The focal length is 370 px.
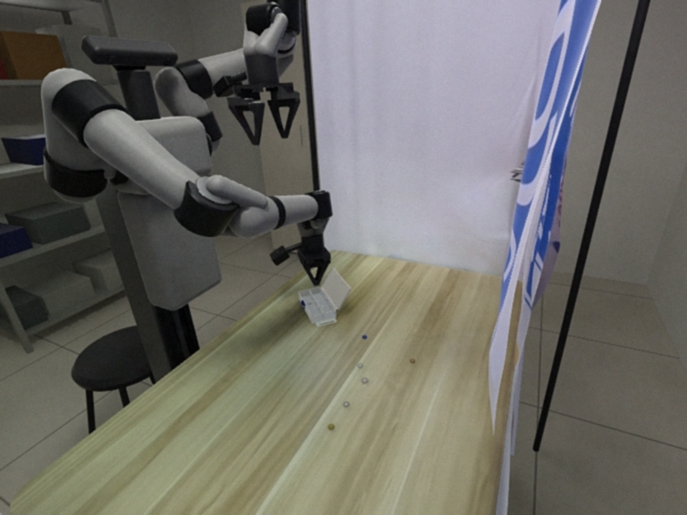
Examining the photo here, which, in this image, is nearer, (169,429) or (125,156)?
(125,156)

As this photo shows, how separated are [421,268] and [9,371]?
2195 mm

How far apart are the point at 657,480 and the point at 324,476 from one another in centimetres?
137.6

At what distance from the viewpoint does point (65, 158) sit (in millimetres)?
624

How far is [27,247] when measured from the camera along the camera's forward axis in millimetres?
2039

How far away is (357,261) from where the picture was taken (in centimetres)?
122.2

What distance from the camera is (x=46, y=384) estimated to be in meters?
1.834

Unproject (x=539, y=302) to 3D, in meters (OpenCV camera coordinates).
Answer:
(1.213, 0.279, 2.301)

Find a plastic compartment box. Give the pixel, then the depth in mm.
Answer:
[311, 300], 1000 mm

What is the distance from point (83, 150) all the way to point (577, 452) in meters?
1.744

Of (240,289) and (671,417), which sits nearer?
(671,417)

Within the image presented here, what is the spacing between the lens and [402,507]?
0.504 m

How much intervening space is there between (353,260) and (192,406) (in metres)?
0.681

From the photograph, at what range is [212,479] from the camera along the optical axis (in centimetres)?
55.2

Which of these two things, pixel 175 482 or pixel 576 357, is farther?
pixel 576 357

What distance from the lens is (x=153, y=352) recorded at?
1036 millimetres

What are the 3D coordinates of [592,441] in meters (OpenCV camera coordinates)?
(0.944, 0.697, 1.411)

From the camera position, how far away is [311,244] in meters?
0.924
